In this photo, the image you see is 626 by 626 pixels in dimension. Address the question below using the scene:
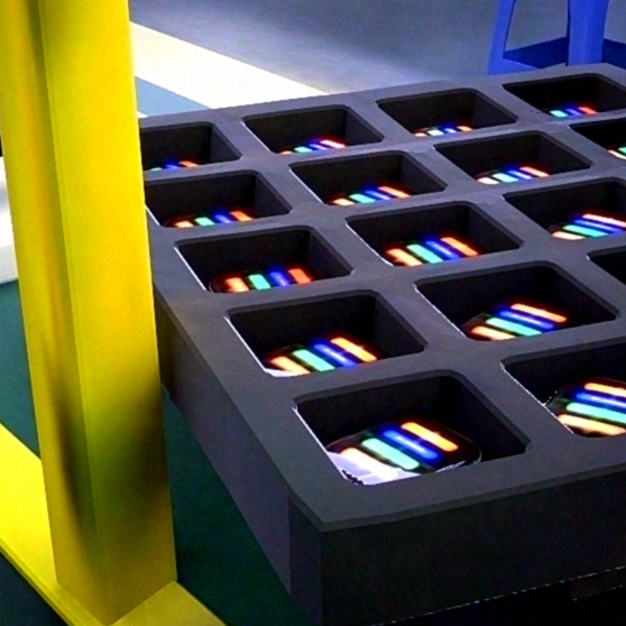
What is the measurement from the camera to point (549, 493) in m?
0.451

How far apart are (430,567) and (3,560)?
9.84 inches

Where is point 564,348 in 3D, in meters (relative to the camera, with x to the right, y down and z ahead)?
(0.090, 0.013, 0.535)

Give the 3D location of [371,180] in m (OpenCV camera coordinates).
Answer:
(0.029, -0.066, 0.741)

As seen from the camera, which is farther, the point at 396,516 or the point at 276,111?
the point at 276,111

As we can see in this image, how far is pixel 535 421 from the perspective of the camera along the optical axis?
0.485 m

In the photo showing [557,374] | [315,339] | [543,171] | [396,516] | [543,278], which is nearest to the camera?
[396,516]

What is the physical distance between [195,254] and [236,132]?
5.75 inches

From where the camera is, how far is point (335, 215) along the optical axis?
0.661m

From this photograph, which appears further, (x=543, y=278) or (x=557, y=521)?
(x=543, y=278)

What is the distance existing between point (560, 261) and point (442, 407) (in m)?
0.114

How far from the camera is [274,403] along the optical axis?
500 mm

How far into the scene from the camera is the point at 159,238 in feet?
2.091

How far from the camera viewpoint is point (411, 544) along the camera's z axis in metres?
0.441

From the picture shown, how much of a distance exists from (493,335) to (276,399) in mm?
108

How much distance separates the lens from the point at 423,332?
54.7 centimetres

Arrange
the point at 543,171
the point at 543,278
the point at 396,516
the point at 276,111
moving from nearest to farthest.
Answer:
the point at 396,516
the point at 543,278
the point at 543,171
the point at 276,111

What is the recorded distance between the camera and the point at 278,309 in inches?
22.67

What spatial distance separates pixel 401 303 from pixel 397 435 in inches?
3.34

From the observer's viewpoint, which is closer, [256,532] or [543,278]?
[256,532]

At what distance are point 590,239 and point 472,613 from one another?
0.168m

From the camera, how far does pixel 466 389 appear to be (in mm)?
511

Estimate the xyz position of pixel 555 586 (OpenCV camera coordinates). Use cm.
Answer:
(8.5, 9.6, 52.9)
